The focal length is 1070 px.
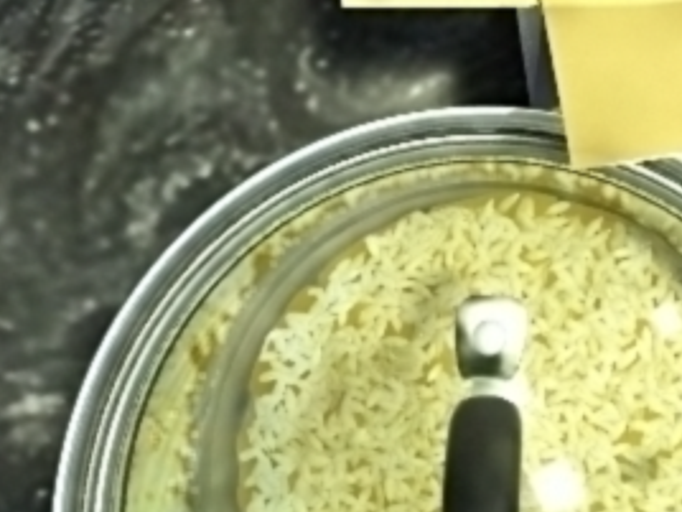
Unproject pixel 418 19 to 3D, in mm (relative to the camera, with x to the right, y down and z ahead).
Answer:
(24, -72, 323)

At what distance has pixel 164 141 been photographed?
33.4 centimetres

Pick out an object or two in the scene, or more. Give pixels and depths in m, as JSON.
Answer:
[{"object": "silver pot", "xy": [334, 146], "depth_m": 0.226}]

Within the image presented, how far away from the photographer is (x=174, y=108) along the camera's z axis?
1.096 ft

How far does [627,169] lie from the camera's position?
8.69 inches

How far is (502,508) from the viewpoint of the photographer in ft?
0.552

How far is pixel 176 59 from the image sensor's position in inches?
13.16

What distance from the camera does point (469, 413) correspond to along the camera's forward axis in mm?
180

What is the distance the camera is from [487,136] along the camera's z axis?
22.5cm

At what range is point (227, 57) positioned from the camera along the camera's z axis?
0.332 meters

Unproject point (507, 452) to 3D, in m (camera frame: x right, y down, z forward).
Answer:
(0.027, 0.032, 0.173)
